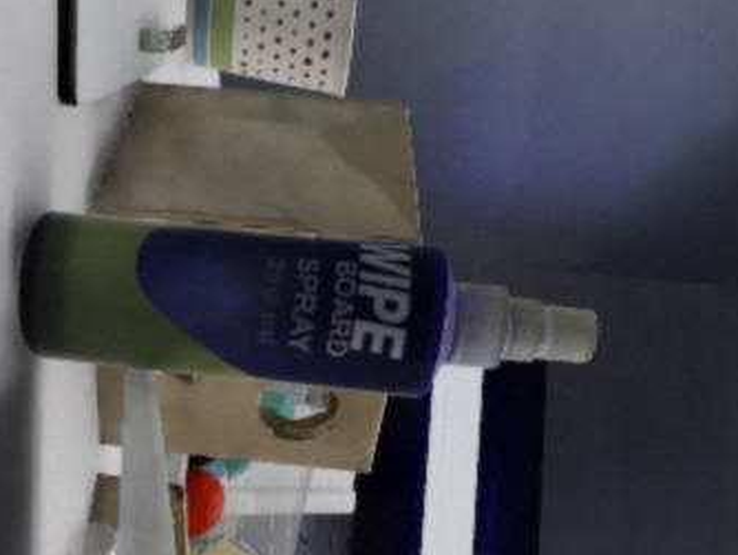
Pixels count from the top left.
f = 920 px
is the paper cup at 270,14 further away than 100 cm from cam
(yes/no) no
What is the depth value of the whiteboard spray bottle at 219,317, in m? 0.287
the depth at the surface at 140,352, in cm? 29.2
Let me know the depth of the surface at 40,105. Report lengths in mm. 297
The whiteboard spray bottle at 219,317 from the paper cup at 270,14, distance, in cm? 40.4
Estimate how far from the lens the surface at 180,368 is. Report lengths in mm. 299
